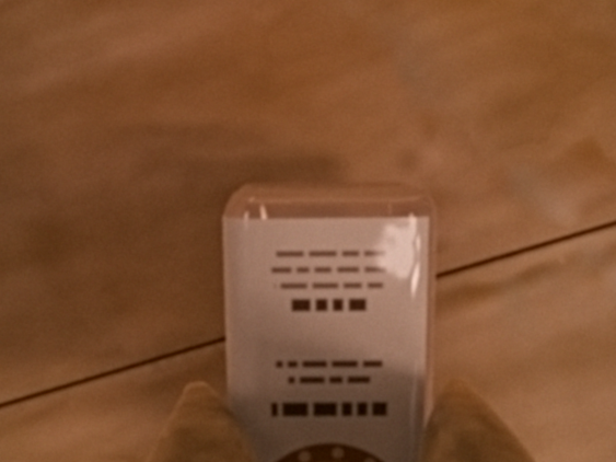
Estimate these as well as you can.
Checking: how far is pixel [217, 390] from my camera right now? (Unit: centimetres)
22.9 cm.

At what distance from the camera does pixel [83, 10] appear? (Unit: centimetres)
20.7 cm.

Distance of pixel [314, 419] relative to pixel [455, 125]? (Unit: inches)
4.8 in.

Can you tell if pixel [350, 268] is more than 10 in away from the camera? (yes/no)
No.

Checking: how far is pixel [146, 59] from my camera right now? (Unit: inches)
8.2 in.

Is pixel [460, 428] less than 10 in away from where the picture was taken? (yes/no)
Yes.

